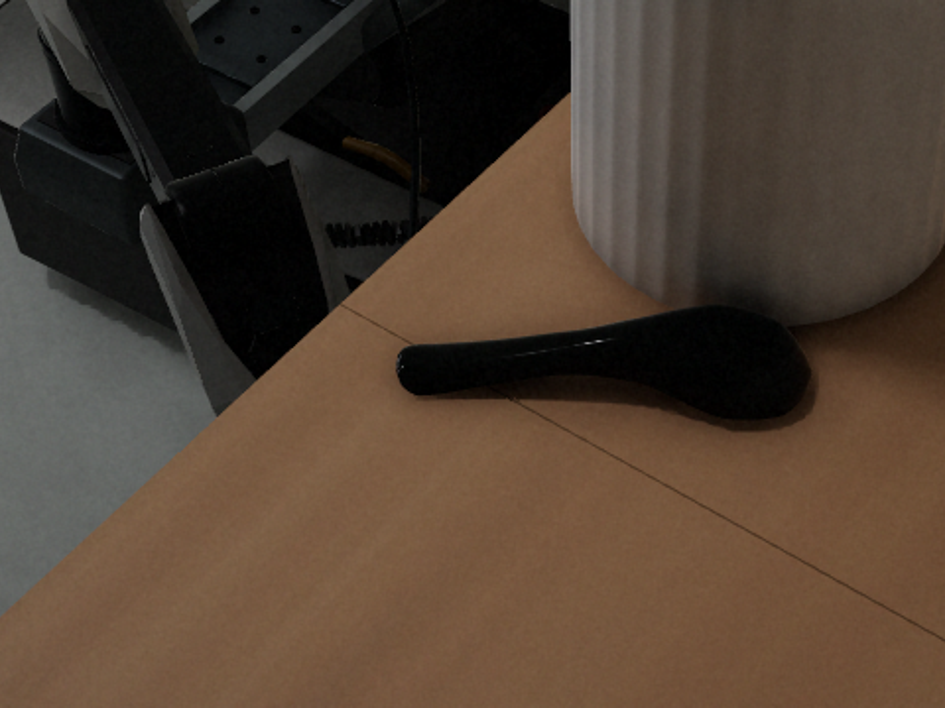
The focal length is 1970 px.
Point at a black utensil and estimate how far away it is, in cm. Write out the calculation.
Position in the image: (693, 341)
Edge pixels: (474, 342), (810, 368)
Apparent size = √((810 - 474)² + (368 - 342)²) = 337 px
Physical size ≈ 12.2 cm
Distance from the camera = focal length · physical size / apparent size = 1970 · 12.2 / 337 = 71.3 cm
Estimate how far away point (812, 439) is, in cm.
70.1
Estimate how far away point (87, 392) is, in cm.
175.8
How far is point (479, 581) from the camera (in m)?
0.66
